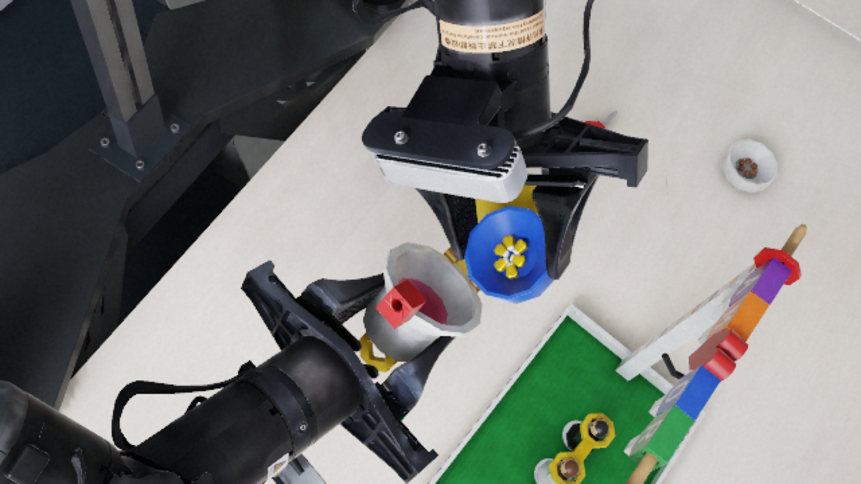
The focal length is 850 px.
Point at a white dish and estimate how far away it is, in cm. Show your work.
Pixel: (736, 151)
Endpoints: (730, 147), (768, 185)
Apparent size = sqrt((768 - 730)**2 + (185 - 147)**2) = 54 px
Actual size ~ 5.8 cm
Distance from the camera = focal length * actual size / apparent size = 850 * 5.8 / 54 = 91.3 cm
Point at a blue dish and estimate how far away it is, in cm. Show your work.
Pixel: (487, 234)
Endpoints: (496, 209), (516, 303)
Apparent size = sqrt((516 - 496)**2 + (303 - 209)**2) = 96 px
Actual size ~ 6.0 cm
Distance from the camera = focal length * actual size / apparent size = 850 * 6.0 / 96 = 53.1 cm
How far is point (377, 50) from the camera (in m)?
0.934
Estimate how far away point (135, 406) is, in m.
0.737
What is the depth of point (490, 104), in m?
0.416
